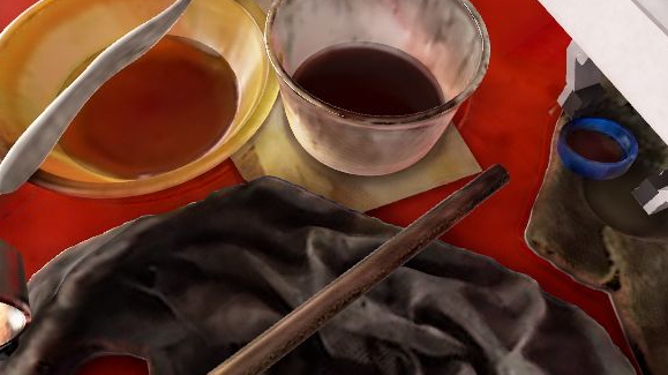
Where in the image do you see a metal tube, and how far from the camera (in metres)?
[319,308], 0.220 metres

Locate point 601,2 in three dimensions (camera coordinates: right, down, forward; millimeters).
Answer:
(125, -86, 247)

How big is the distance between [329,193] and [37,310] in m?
0.146

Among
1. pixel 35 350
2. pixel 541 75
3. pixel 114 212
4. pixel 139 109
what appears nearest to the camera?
pixel 35 350

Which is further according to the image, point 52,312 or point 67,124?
point 67,124

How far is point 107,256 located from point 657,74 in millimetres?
255

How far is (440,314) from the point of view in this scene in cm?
24.9

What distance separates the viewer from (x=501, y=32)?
360 mm

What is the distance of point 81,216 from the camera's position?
10.85 inches

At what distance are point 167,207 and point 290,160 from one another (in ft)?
0.230

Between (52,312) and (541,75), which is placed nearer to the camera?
(52,312)

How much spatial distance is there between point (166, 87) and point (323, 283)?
0.492ft

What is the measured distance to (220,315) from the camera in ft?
0.766

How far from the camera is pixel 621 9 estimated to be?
23.8cm

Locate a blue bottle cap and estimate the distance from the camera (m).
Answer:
(597, 143), 0.302 m

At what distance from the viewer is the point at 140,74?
311mm

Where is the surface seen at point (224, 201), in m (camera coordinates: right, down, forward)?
(-0.054, 0.007, 0.261)

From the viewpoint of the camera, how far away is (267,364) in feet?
0.692

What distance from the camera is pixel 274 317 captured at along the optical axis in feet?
0.785
